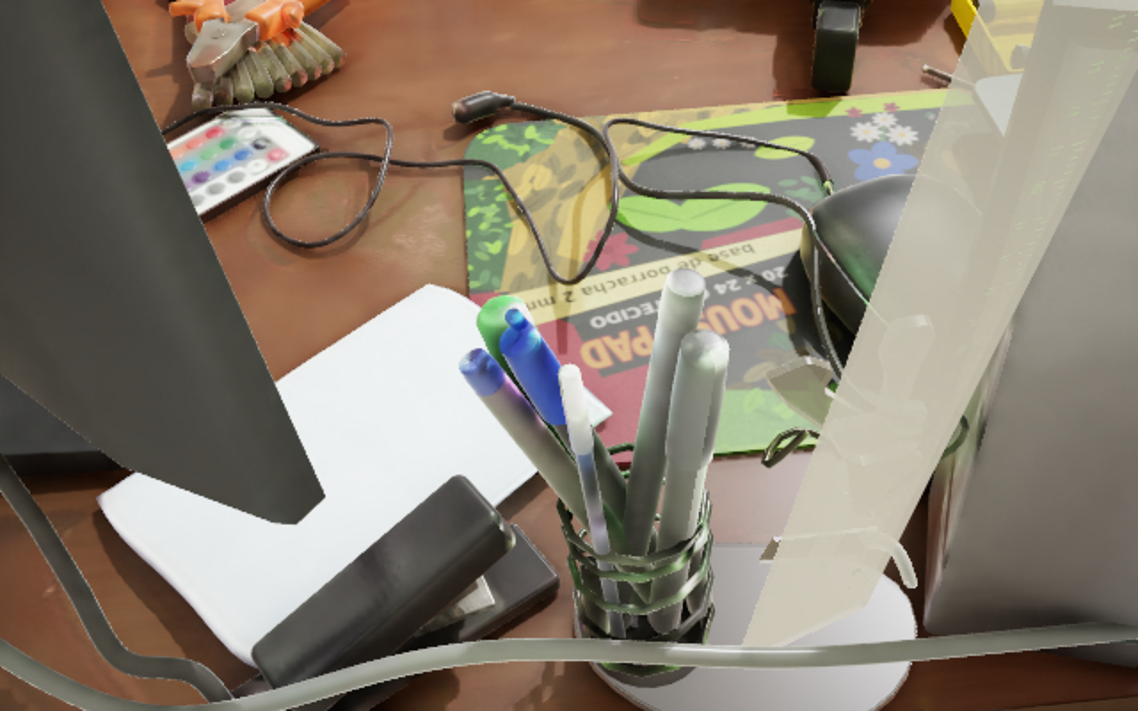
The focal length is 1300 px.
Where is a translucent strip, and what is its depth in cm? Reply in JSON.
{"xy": [854, 486], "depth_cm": 31.9}
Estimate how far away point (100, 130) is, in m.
0.234
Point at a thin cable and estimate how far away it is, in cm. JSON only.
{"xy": [817, 166], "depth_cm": 55.0}
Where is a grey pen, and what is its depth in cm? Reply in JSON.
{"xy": [699, 375], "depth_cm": 27.8}
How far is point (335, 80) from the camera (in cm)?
61.5
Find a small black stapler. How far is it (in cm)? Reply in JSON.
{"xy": [447, 551], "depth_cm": 37.2}
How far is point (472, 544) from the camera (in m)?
0.373
